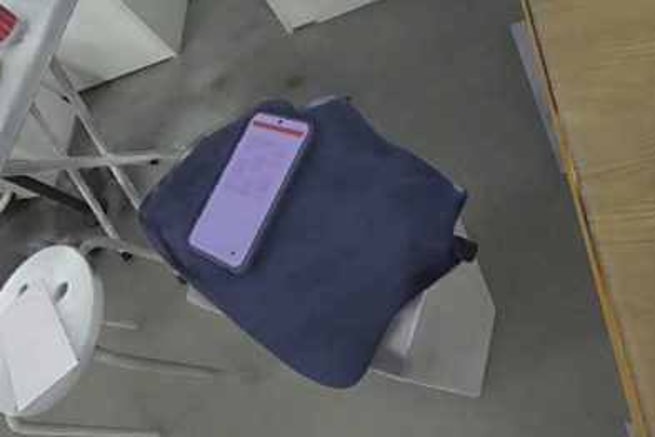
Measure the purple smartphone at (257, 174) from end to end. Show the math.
Actual span ≈ 15.9 cm
Endpoints: (214, 261), (286, 116)
Apparent span = √((286 − 214)² + (261 − 116)²) = 162 px
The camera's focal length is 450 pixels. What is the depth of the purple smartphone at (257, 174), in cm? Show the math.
Distance = focal length × actual span ÷ apparent span = 450 × 15.9 ÷ 162 = 44.2 cm
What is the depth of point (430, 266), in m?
0.360
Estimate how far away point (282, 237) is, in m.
0.412
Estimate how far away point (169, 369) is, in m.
0.857
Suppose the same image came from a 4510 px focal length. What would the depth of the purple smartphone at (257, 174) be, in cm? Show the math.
Distance = focal length × actual span ÷ apparent span = 4510 × 15.9 ÷ 162 = 442.6 cm
